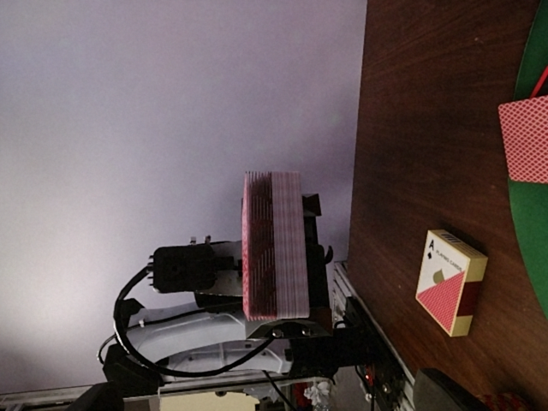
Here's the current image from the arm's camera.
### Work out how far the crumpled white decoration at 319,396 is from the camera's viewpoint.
It's roughly 781 millimetres from the lens.

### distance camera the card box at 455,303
The depth is 306 millimetres.

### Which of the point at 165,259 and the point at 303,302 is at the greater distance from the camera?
The point at 165,259, I'd say.

